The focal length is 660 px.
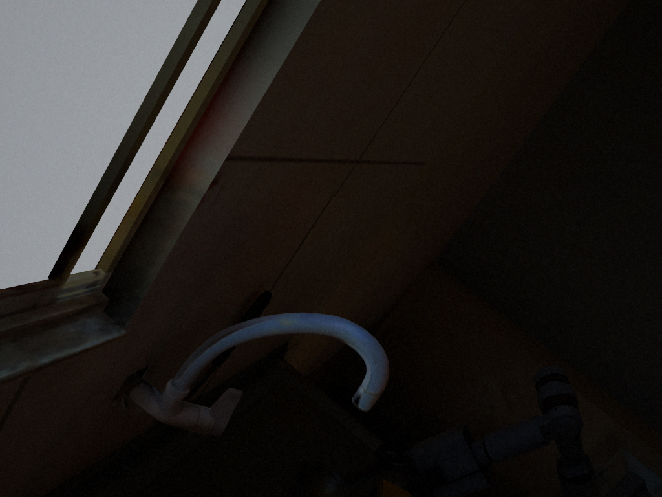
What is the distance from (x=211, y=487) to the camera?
92.5cm

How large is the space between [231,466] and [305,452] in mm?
175

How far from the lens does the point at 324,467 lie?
105.5 centimetres

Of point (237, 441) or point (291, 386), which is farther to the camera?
point (291, 386)

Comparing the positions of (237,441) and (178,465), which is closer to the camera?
(178,465)

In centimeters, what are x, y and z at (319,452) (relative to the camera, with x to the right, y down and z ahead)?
(-2.0, 35.2, 114.6)

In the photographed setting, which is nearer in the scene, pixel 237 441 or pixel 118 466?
pixel 118 466

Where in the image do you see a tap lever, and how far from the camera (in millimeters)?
(224, 413), 722 millimeters

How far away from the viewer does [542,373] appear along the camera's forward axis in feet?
3.043

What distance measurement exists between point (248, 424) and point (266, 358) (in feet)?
0.536

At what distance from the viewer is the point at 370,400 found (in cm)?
62.0

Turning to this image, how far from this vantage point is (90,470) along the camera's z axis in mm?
773

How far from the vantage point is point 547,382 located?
0.914m

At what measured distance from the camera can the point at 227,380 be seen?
109.6 centimetres

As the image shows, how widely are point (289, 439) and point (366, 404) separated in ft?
1.797

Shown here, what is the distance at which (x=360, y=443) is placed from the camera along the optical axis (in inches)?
49.24

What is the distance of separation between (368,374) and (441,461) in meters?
0.368

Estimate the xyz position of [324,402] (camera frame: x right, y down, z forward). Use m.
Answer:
(-0.012, 0.300, 1.292)
